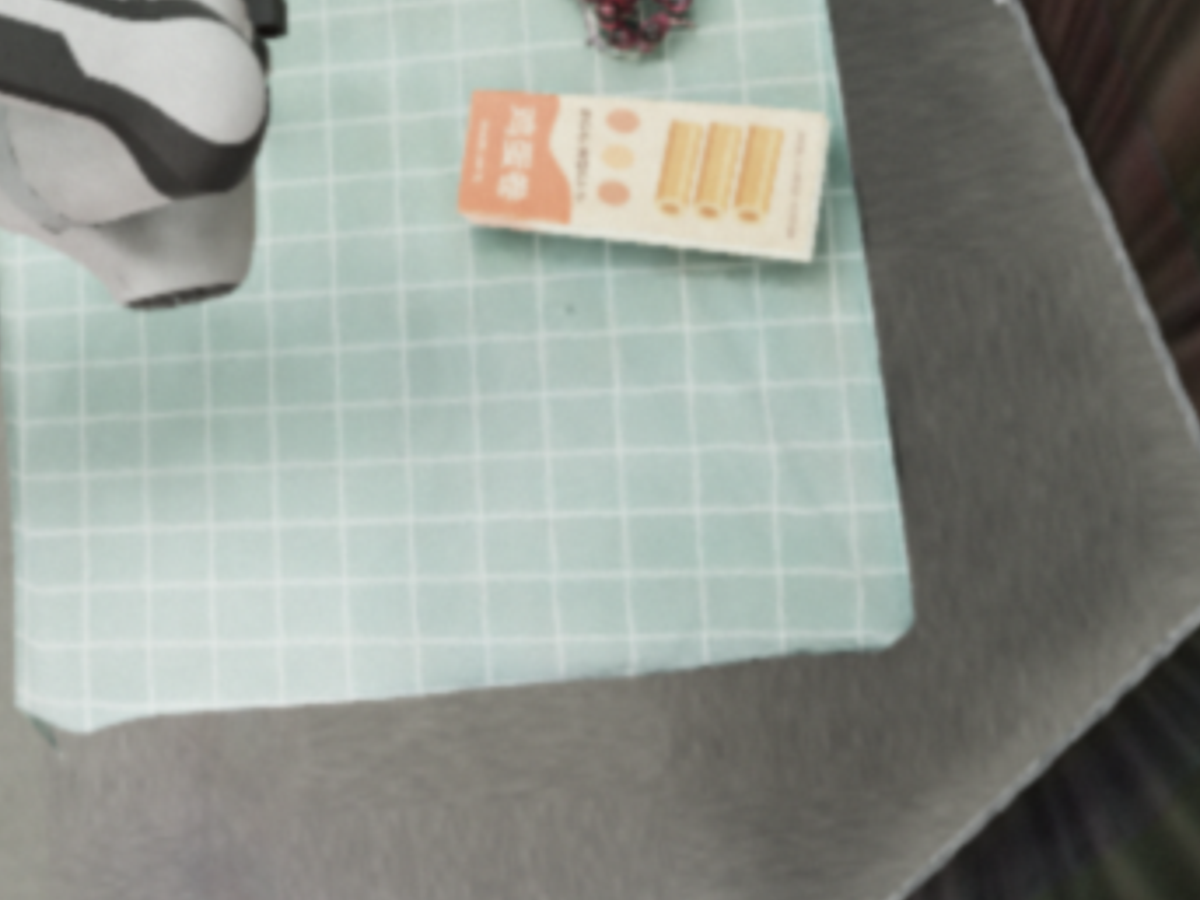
[INFO] the biscuit box at x=565, y=162 measured width: 3 inches
[INFO] length of the biscuit box at x=565, y=162: 9 inches
[INFO] the biscuit box at x=565, y=162 camera depth: 44 inches
